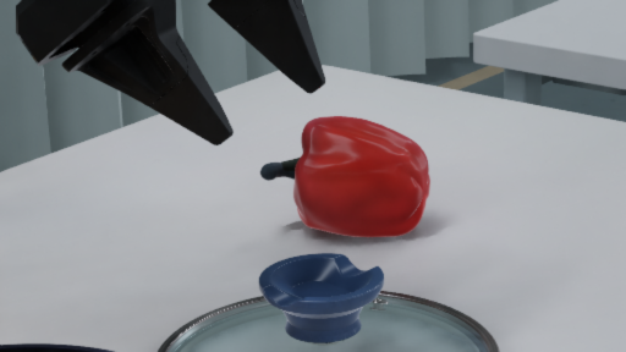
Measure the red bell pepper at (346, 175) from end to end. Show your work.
True size ~ 8.8 cm
Edge pixels: (285, 161), (428, 195)
Size in the image = sqrt((428 - 285)**2 + (195 - 161)**2) = 147 px
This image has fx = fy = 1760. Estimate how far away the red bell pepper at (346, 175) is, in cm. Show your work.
Distance from the camera = focal length * true size / size in the image = 1760 * 8.8 / 147 = 105.4 cm
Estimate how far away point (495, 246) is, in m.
1.017
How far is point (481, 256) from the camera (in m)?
1.004
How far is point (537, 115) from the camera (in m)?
1.247
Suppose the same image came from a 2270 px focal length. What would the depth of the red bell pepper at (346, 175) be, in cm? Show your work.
Distance from the camera = focal length * true size / size in the image = 2270 * 8.8 / 147 = 135.9 cm
